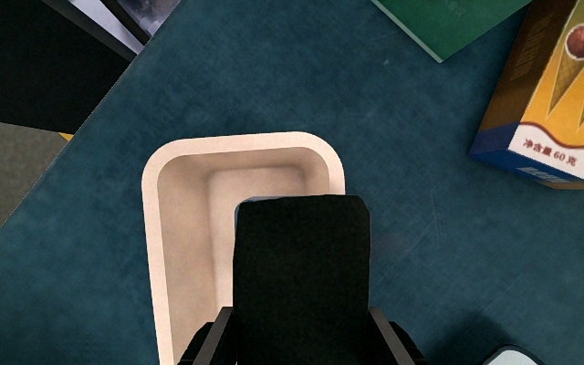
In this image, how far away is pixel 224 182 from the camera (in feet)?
0.485

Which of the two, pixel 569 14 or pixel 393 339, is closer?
pixel 393 339

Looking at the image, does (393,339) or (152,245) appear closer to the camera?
(393,339)

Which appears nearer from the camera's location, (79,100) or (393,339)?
(393,339)

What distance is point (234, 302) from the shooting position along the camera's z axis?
70 mm

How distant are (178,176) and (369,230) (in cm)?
11.7

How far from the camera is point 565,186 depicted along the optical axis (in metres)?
0.145

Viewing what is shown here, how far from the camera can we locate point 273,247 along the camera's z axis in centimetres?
6.8

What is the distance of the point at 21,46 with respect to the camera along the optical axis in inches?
6.76

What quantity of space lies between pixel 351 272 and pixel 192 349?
62 millimetres

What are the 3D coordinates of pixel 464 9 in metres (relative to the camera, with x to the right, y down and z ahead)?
(0.108, -0.108, 0.111)

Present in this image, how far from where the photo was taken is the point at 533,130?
123 mm

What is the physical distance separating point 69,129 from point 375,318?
0.421m

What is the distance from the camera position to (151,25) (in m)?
0.281

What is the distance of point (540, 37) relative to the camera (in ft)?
0.423

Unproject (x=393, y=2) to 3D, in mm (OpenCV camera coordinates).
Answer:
(76, -135, 133)

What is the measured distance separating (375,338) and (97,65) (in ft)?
1.258

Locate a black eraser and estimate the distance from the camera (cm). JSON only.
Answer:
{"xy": [305, 297], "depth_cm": 6.9}
